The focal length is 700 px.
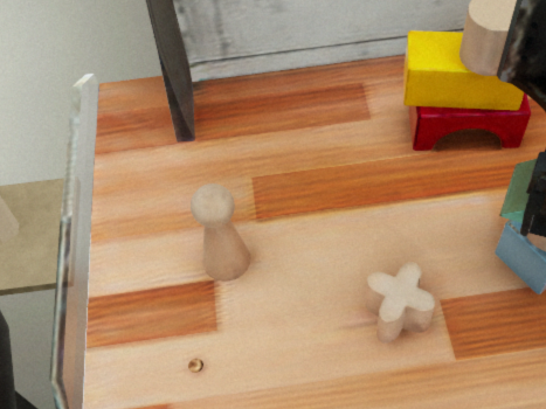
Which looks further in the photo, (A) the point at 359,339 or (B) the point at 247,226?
(B) the point at 247,226

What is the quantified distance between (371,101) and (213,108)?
0.09 m

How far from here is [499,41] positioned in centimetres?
32.0

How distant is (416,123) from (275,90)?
0.10 metres

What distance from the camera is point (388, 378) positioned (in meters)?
0.32

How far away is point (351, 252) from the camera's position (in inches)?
14.03

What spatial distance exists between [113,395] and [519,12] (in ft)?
0.78

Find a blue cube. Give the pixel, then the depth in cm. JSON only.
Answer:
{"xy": [536, 268], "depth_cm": 32.3}

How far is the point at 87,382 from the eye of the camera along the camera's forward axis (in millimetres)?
328

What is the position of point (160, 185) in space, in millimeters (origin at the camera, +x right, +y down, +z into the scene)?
(-62, -11, 390)

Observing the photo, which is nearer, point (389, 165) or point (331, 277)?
point (331, 277)

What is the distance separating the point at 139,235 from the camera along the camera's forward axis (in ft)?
1.22

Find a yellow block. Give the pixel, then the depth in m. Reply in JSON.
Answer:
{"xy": [427, 77], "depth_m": 0.350}

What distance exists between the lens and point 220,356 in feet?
1.08

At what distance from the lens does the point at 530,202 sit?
0.24 m

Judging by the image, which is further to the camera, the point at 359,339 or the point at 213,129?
the point at 213,129

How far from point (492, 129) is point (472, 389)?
5.58 inches

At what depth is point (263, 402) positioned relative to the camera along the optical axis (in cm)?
31.6

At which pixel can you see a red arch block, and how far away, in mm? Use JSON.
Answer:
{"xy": [504, 123], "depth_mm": 368}

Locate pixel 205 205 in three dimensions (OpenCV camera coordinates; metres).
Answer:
(-0.030, 0.000, 0.308)
